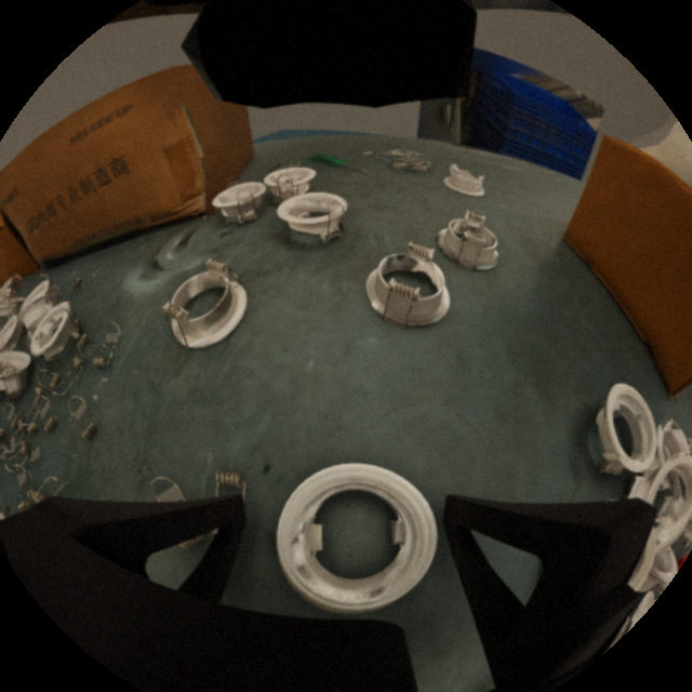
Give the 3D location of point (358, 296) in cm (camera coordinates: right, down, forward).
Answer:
(0.9, -3.4, 19.2)

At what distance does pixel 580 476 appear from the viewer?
112mm

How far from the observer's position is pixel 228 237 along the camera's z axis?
0.244 m

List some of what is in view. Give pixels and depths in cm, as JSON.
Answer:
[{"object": "brown cardboard box", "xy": [141, 134], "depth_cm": 16.5}, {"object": "white housing", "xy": [415, 539], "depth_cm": 8.6}]

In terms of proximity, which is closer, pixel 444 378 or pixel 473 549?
pixel 473 549

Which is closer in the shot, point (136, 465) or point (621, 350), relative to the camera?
point (136, 465)

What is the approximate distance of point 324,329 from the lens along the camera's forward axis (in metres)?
0.176

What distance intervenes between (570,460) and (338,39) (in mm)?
198

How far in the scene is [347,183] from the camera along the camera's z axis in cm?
31.3

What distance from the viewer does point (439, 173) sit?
1.151 ft

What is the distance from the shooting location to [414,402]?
0.480 ft

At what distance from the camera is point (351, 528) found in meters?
0.109

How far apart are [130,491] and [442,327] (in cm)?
22.3

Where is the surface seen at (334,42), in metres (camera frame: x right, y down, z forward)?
(-0.001, -0.026, 0.014)

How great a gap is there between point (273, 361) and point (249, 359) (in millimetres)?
16

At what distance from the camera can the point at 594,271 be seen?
22.8 centimetres

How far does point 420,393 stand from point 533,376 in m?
0.083

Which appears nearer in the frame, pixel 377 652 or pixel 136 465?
pixel 377 652
